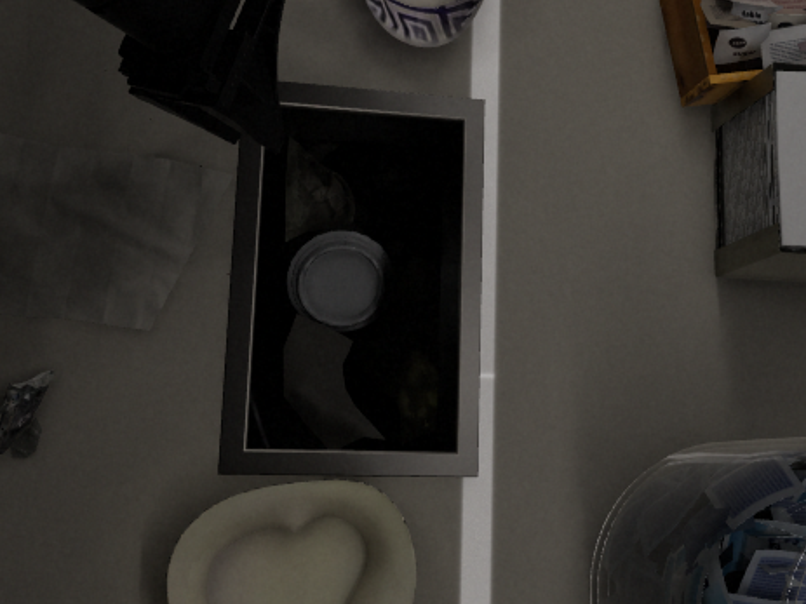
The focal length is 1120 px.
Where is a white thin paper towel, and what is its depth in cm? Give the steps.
Location: (107, 263)
Endpoints: (74, 320), (101, 151)
Apparent span = sqrt((101 - 74)**2 + (320 - 151)**2) = 171 px
True span ~ 12.1 cm
Distance = focal length * true span / apparent span = 1120 * 12.1 / 171 = 79.3 cm
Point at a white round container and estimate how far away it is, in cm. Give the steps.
Location: (361, 270)
Endpoints: (303, 243), (377, 317)
Apparent span = sqrt((377 - 303)**2 + (317 - 243)**2) = 105 px
True span ~ 9.6 cm
Distance = focal length * true span / apparent span = 1120 * 9.6 / 105 = 102.4 cm
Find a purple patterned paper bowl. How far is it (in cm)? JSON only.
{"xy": [411, 9], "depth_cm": 86.7}
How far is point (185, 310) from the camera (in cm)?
79.5
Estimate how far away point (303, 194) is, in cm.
101.6
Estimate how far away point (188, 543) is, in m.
0.733
